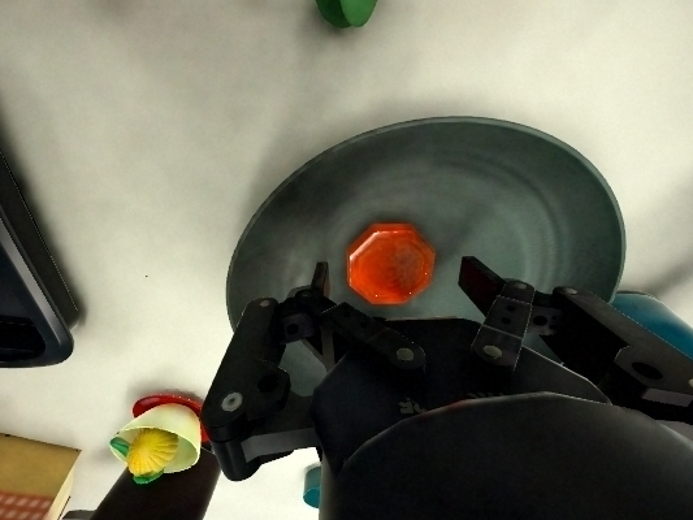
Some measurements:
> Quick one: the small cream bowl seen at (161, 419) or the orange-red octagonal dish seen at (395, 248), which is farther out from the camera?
small cream bowl
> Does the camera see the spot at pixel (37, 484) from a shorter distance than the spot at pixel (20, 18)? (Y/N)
N.
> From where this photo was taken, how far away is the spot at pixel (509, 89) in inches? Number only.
5.1
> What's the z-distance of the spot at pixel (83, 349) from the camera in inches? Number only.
9.0
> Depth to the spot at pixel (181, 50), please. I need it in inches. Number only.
4.6
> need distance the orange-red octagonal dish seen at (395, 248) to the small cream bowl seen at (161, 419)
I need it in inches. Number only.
11.0
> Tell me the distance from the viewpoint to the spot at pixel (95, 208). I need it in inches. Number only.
6.2
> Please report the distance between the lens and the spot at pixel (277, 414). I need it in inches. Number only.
2.8
